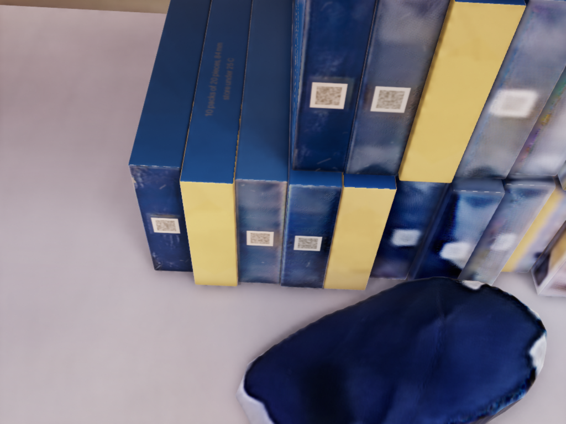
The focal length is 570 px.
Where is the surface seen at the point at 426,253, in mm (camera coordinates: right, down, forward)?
(83, 24, 330)

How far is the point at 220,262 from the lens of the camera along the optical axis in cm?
33.9

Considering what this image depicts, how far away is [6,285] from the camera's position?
13.99 inches

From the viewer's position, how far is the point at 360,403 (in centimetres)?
28.9

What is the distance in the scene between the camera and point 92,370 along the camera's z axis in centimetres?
32.5

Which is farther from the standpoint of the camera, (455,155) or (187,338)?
(187,338)

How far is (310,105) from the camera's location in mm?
254

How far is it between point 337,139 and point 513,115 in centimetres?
7.9

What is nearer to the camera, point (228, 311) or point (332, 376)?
point (332, 376)

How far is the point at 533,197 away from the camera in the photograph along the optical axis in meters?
0.30

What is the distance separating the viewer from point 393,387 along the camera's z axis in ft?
0.95

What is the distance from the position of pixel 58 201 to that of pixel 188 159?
0.15 meters

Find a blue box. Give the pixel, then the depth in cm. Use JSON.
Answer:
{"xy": [319, 46], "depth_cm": 22.9}

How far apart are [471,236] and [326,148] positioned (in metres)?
0.10

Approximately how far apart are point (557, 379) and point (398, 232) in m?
0.13

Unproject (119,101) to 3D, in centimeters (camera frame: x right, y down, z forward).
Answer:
(-13.1, -8.9, 46.1)

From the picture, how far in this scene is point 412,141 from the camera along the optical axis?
265mm

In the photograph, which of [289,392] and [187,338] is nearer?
[289,392]
